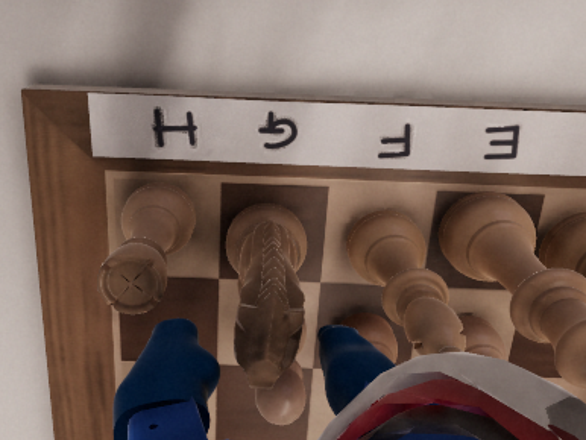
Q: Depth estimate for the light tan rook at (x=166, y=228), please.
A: 17.7 cm
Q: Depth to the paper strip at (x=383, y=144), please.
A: 19.3 cm
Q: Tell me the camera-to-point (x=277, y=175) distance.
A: 19.7 cm
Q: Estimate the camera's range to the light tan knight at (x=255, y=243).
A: 17.6 cm
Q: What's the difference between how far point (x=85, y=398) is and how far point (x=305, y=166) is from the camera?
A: 3.3 cm
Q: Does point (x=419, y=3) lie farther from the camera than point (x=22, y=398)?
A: No
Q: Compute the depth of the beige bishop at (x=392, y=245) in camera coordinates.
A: 18.9 cm
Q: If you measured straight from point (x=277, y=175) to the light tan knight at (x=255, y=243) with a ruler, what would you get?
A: 3.2 cm
